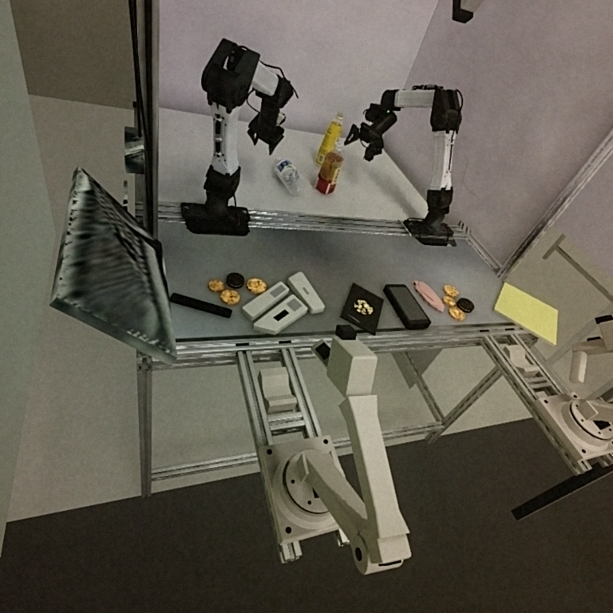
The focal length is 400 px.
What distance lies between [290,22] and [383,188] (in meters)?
0.75

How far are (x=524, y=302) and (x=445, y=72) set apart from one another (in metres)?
1.03

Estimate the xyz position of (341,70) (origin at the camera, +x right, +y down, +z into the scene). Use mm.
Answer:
(155, -1055, 1777)

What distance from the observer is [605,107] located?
110.8 cm

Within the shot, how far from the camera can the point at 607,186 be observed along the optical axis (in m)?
1.84

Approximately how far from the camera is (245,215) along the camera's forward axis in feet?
4.01

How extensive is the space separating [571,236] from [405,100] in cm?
119.9

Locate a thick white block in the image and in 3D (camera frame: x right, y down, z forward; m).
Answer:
[296,281], at (-0.027, -0.067, 1.057)

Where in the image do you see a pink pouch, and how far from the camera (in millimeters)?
(434, 302), 1169 millimeters

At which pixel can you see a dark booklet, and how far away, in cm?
(365, 310), 106.7 cm

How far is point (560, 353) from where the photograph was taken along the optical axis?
207.2 centimetres

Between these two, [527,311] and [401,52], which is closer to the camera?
[527,311]

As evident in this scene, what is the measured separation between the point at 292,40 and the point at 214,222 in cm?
99.0

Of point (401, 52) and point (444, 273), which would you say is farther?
point (401, 52)

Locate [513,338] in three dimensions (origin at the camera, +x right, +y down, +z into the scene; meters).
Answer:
(0.616, 0.094, 1.181)

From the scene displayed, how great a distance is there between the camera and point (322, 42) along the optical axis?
1.67 metres

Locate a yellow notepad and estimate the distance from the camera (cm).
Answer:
(529, 317), 125.6 cm

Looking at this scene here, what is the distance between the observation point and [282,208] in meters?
1.36

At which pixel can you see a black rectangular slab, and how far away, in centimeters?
(407, 314), 108.1 centimeters

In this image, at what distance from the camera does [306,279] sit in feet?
3.52

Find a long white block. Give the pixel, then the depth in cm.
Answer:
(270, 299), 98.7 cm

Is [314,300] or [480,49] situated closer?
[314,300]

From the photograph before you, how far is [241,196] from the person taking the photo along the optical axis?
1344mm
